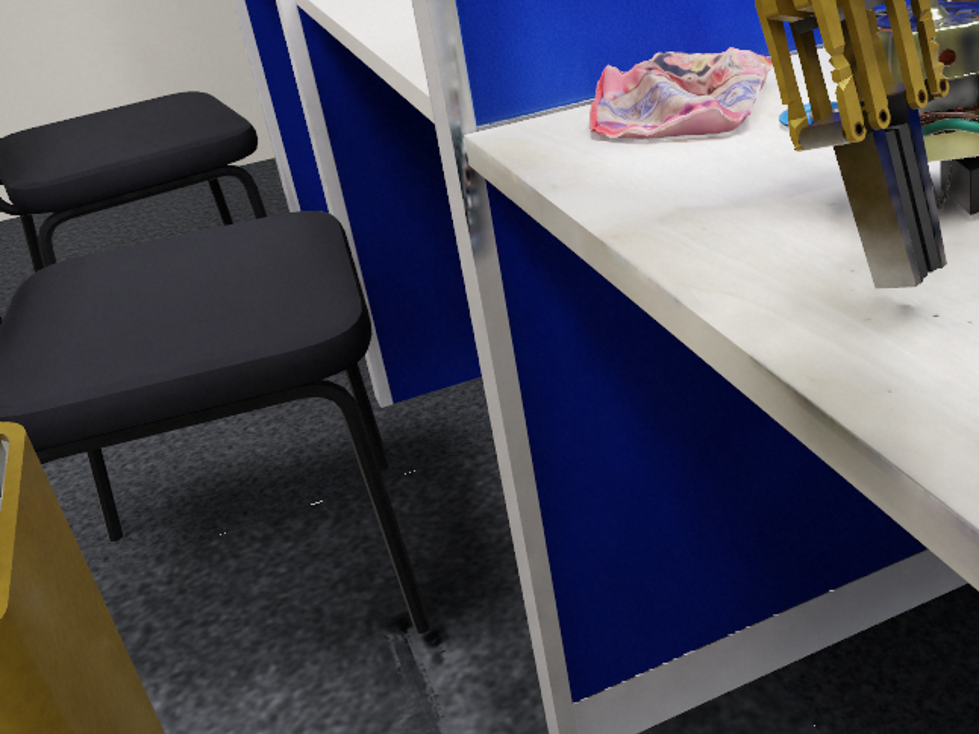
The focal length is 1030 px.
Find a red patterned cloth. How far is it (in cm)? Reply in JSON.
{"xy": [670, 87], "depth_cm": 75.2}
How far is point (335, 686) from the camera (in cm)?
130.9
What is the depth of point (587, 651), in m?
1.103
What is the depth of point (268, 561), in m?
1.537
